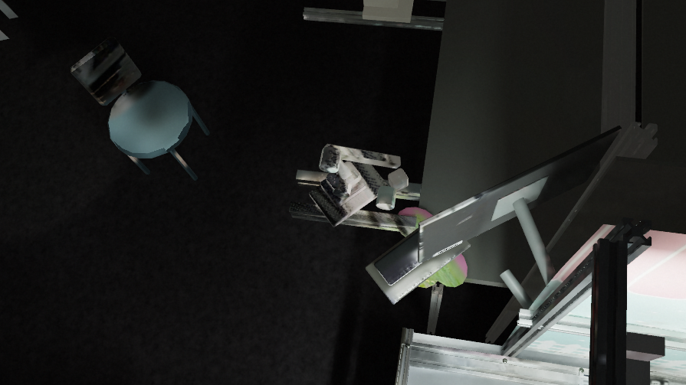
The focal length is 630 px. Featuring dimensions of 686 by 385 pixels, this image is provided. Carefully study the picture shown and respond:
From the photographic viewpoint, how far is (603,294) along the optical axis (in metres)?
0.67

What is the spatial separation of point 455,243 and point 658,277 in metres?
0.38

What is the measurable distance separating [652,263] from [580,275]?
11.2cm

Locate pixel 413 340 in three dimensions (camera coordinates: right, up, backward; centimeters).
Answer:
(19.2, -40.2, -170.0)

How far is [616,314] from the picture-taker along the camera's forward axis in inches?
26.06

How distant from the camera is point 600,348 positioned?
0.65 metres

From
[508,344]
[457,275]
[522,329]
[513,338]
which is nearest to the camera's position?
[522,329]

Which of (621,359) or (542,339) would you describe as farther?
(542,339)

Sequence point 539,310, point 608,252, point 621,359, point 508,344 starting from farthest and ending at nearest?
point 508,344 → point 539,310 → point 608,252 → point 621,359

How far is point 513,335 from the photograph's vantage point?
1.47 metres

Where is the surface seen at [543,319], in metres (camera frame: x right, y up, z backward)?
(0.362, -0.229, -1.127)

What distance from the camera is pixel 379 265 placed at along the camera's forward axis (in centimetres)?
133.4

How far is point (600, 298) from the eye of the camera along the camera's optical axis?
2.194 ft

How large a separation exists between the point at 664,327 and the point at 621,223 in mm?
616

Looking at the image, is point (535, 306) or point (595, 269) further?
point (535, 306)

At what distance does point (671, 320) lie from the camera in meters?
1.14

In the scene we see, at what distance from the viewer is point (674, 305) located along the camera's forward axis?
41.67 inches

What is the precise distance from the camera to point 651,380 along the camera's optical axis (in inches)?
62.60

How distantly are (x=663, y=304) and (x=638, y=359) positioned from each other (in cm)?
40.6

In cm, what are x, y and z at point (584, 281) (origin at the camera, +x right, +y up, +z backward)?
(33.0, -12.1, -85.5)

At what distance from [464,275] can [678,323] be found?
24.07 inches

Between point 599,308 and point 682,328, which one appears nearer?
point 599,308

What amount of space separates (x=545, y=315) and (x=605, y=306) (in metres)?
0.45
